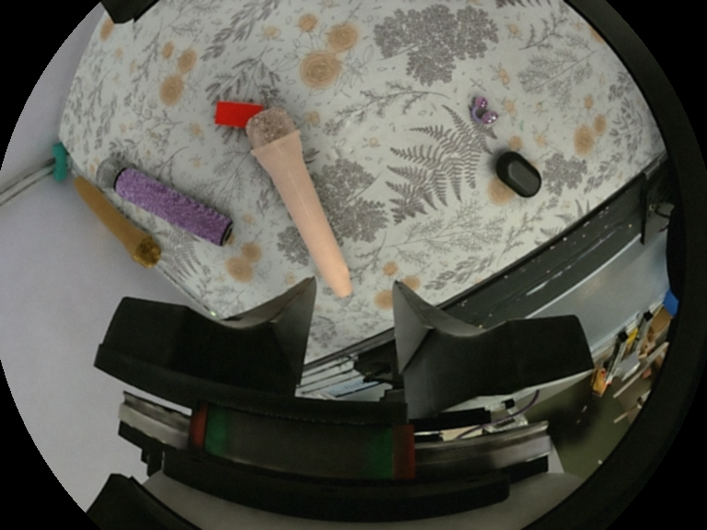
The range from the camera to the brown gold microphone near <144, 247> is 28 cm.
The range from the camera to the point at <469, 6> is 13 cm.
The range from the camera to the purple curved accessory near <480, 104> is 19 cm.
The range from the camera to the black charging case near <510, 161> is 21 cm.
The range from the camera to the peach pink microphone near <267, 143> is 19 cm.
